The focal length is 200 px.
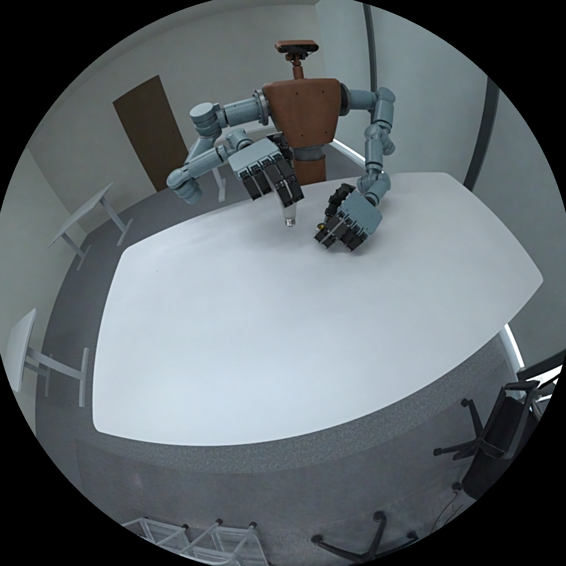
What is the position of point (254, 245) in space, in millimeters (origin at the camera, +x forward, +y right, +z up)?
(601, -87, 114)

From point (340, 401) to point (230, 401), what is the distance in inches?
8.79

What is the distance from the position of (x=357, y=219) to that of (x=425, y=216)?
37.0 cm

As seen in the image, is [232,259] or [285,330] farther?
[232,259]

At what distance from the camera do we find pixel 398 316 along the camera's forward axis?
40.8 cm

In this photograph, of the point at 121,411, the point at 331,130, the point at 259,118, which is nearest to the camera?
the point at 121,411

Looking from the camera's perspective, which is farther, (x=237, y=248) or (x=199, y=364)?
(x=237, y=248)

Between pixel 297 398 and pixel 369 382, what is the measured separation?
14.8 cm

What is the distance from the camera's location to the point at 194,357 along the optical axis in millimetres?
426

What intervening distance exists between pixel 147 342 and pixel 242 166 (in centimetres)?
51.7

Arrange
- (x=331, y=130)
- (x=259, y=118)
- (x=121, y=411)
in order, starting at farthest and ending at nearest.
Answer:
(x=331, y=130)
(x=259, y=118)
(x=121, y=411)

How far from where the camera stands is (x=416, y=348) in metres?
0.358

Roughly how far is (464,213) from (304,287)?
0.782 meters

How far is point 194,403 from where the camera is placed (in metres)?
0.362

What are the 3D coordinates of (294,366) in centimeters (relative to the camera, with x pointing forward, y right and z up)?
(38.8, 2.3, -17.1)

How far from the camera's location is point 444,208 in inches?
23.44

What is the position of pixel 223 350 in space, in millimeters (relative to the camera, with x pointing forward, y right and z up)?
(428, -136, -155)

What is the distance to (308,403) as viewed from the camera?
1.116 ft

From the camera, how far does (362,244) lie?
0.542m

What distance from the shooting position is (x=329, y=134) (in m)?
0.642

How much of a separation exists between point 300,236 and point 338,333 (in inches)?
12.42

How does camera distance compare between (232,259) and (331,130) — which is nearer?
(232,259)

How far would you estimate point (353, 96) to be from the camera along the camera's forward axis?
53.5 cm
